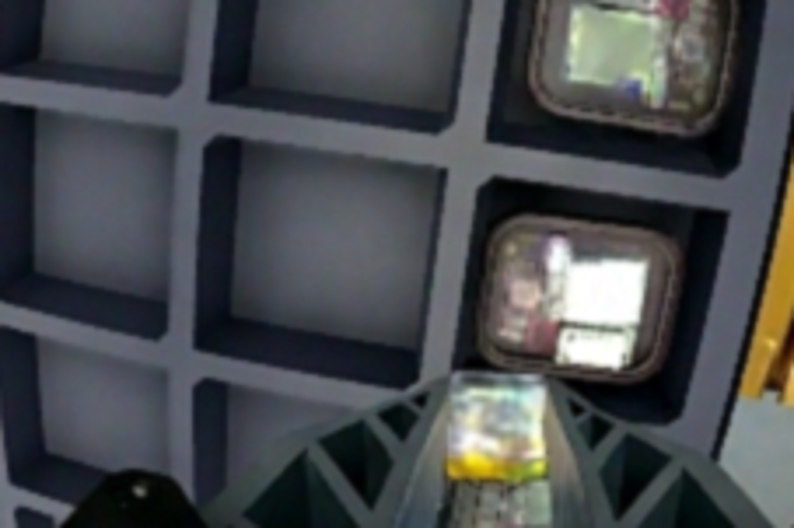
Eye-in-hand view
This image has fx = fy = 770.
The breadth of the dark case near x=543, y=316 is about 4 cm.
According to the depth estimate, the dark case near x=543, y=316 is 16 cm from the camera.
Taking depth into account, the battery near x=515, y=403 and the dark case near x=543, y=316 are 5 cm apart.
